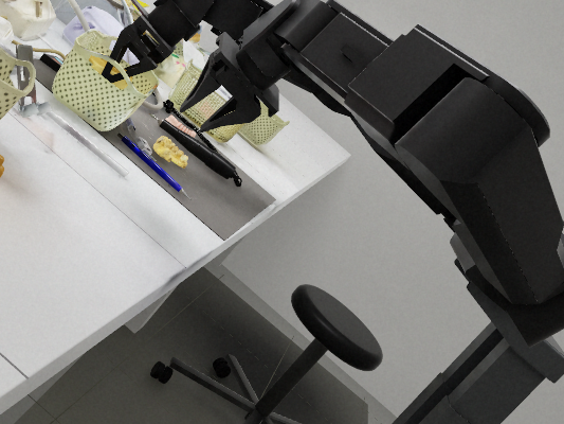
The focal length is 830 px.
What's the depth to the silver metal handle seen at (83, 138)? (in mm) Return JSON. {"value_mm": 1056}
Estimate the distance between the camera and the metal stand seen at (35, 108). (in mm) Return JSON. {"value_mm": 993}
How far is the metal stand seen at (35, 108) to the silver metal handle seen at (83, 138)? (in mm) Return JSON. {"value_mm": 82}
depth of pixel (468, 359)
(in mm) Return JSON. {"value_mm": 1290}
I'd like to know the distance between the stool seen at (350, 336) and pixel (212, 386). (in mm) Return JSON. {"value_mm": 437}
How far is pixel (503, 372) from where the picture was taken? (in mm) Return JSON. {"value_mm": 1192}
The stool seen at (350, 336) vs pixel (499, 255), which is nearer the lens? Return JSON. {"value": "pixel (499, 255)"}
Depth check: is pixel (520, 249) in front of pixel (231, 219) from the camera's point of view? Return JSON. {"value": true}
